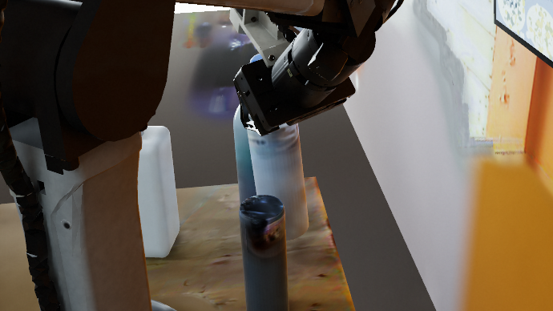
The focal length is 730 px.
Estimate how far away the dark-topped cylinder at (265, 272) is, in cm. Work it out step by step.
Actual size ~ 4.4 cm
Edges: (243, 275), (287, 271)
Size in pixels = sqrt((287 - 243)**2 + (275 - 271)**2) = 44 px
Distance = focal length * actual size / size in pixels = 730 * 4.4 / 44 = 73.0 cm
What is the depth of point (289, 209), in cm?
80.4
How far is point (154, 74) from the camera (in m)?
0.360
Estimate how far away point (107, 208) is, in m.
0.383
